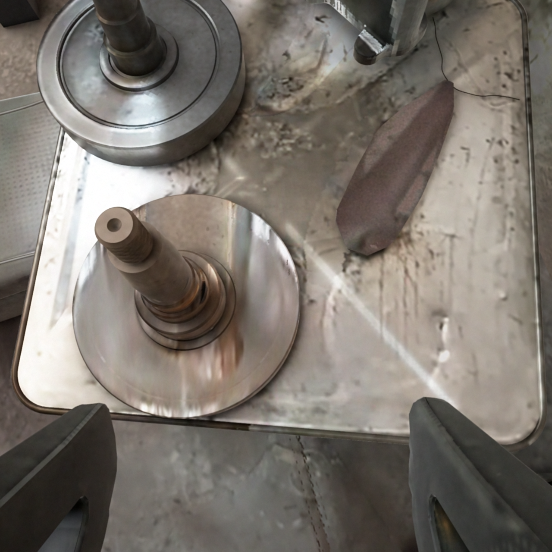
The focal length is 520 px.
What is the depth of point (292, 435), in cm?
47.6
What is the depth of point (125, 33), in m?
0.228
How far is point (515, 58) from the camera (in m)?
0.273
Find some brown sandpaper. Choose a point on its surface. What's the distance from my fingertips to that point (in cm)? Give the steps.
Where the fingertips would meet: pixel (261, 426), depth ≈ 8.8 cm
Brown sandpaper: pixel (425, 126), depth ≈ 25.7 cm
Ahead = object depth - fingertip depth = 25.7 - 8.8 = 16.9 cm
Right of the fingertips ≈ 7.7 cm
Down from the fingertips ≈ -10.0 cm
Distance = √(ahead² + right² + down²) = √(16.9² + 7.7² + (-10.0)²) = 21.1 cm
